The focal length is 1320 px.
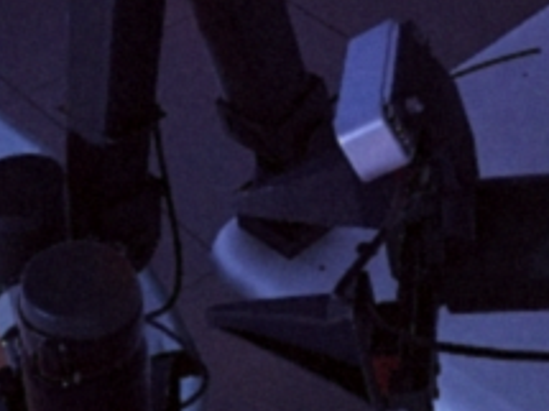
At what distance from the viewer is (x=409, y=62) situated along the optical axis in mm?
513

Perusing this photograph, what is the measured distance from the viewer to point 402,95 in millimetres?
494

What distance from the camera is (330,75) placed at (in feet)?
8.366

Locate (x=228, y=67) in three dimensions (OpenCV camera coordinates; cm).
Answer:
(-3.3, -9.8, 93.8)

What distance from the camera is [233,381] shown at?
6.443 feet

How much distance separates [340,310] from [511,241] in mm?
75

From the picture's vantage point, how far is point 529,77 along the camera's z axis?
4.170ft

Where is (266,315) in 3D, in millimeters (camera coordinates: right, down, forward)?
(-3, 45, 546)

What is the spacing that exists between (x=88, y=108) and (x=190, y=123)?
160.2 cm

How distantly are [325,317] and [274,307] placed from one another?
0.027 meters

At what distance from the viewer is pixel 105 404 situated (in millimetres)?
655

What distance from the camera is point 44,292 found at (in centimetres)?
62.7

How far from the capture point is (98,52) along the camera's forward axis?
79.7 centimetres

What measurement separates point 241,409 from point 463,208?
56.61 inches

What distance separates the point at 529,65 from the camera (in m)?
1.286

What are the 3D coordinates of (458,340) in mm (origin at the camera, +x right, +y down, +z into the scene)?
(139, 103, 1027)
